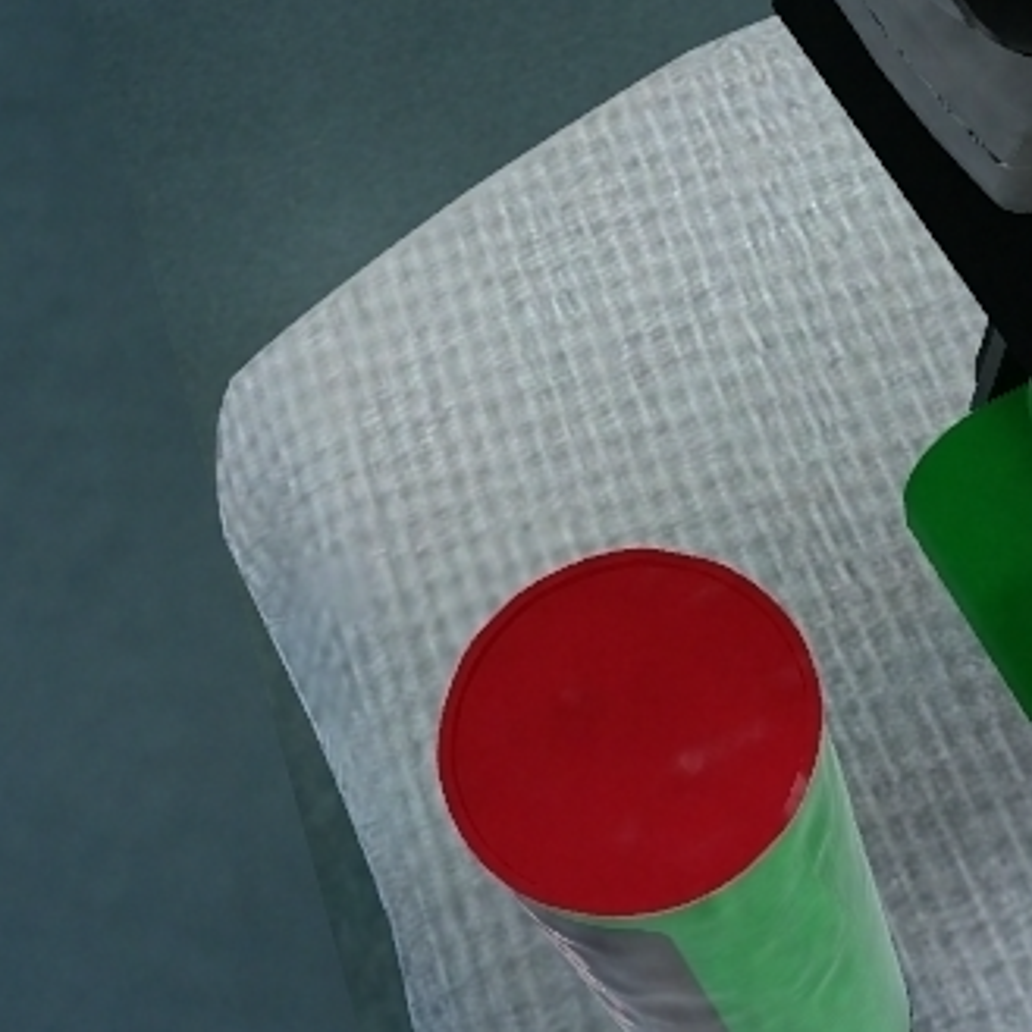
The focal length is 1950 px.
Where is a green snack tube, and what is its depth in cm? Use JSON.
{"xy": [625, 795], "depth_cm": 32.7}
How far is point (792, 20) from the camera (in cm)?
32.6
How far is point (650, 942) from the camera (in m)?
0.330
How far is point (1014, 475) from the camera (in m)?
0.444
